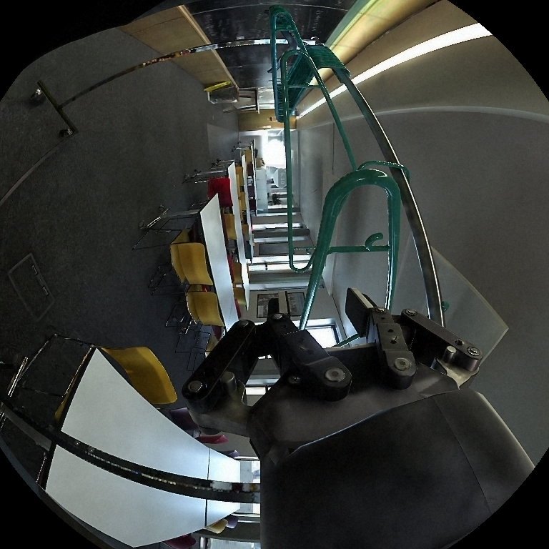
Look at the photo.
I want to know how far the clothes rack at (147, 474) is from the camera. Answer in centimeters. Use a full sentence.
The range from the camera to the clothes rack at (147, 474) is 19.5 centimeters.
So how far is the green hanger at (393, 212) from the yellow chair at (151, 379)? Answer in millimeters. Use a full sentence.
The vector from the green hanger at (393, 212) to the yellow chair at (151, 379) has a length of 1317 millimeters.
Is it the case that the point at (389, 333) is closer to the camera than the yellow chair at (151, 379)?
Yes.
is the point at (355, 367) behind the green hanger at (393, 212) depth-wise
No.
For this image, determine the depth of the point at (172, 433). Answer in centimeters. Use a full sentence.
The z-distance from the camera to the point at (172, 433) is 94.3 centimeters.
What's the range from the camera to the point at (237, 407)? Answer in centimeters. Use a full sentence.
The point at (237, 407) lies at roughly 7.1 centimeters from the camera.
